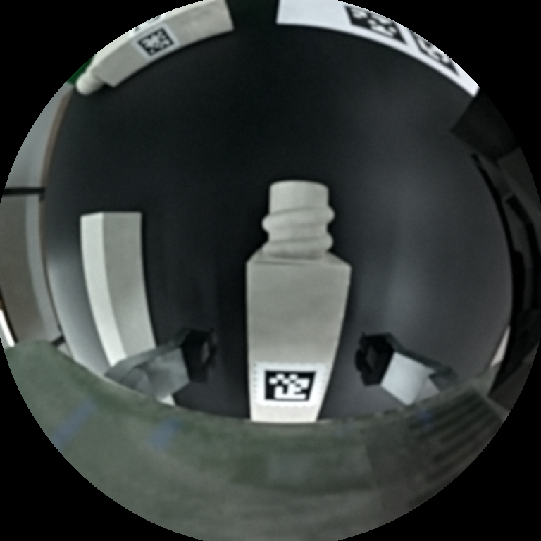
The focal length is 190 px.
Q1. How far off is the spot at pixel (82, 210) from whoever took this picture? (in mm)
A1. 87 millimeters

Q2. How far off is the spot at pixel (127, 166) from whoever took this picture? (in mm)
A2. 79 millimeters

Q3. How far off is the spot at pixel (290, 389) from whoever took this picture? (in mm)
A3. 67 millimeters

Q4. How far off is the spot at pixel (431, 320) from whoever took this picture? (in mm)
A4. 91 millimeters

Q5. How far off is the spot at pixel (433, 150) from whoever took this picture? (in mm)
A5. 67 millimeters

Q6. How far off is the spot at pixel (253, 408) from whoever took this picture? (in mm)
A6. 72 millimeters

